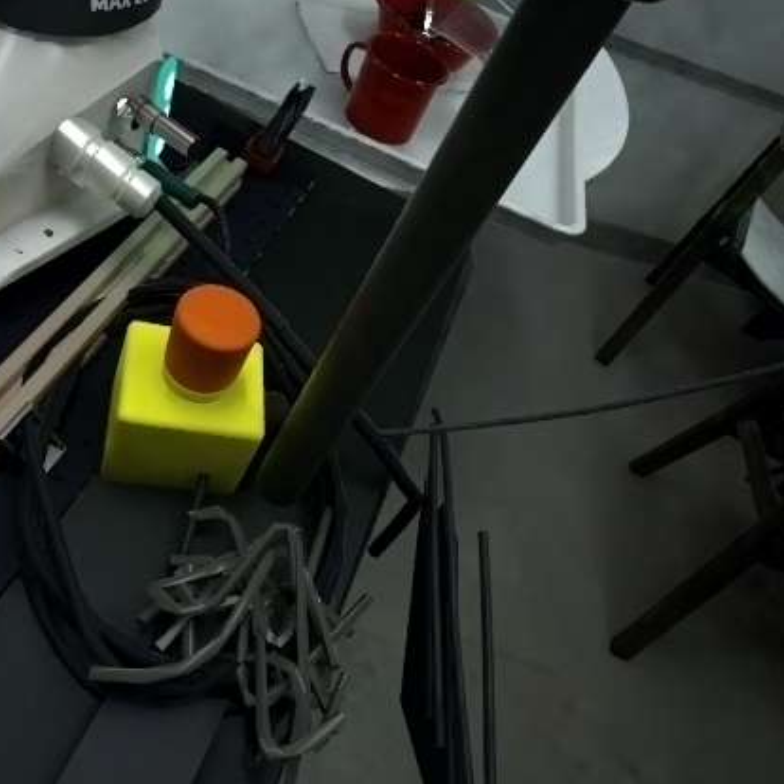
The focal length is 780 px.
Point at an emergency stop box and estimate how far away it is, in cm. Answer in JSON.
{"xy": [178, 428], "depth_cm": 37.2}
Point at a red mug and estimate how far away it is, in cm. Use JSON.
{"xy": [394, 114], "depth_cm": 78.8}
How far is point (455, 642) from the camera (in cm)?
40.3
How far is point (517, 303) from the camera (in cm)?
194.2
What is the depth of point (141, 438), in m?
0.376
